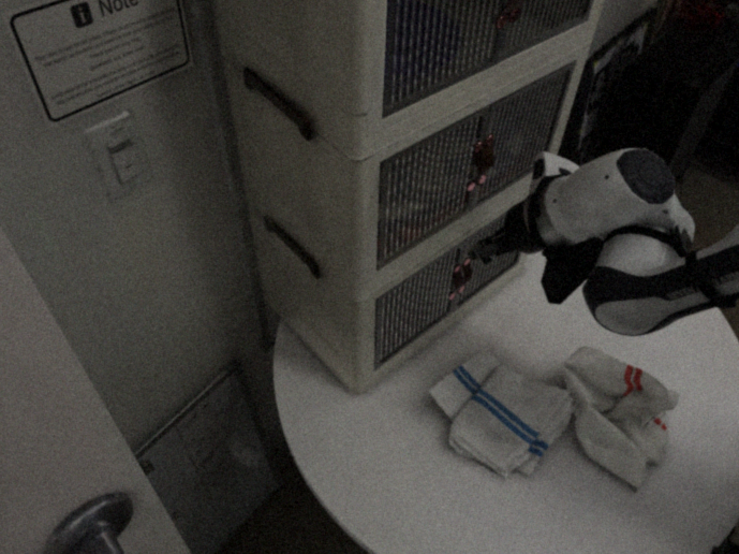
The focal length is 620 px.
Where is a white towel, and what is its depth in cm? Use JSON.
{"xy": [536, 412], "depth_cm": 105.5}
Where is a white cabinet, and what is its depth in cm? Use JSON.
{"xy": [425, 304], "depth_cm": 109.1}
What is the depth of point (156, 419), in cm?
118.5
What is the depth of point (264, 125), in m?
0.86
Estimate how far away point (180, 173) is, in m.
0.93
